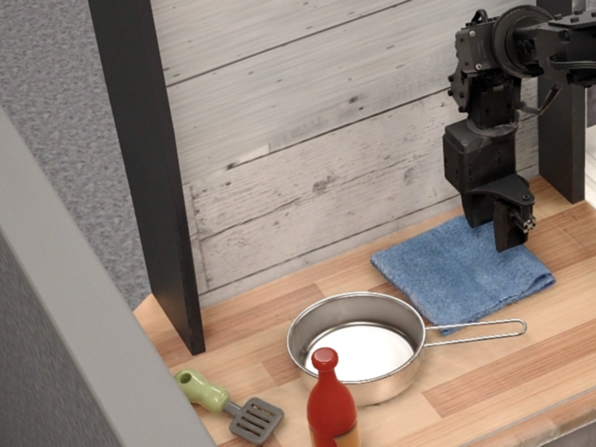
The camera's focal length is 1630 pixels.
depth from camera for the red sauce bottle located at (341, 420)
1.1 metres.
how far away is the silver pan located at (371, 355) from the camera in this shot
1.2 metres.
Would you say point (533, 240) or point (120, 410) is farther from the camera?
Point (533, 240).
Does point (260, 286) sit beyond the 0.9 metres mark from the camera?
Yep.
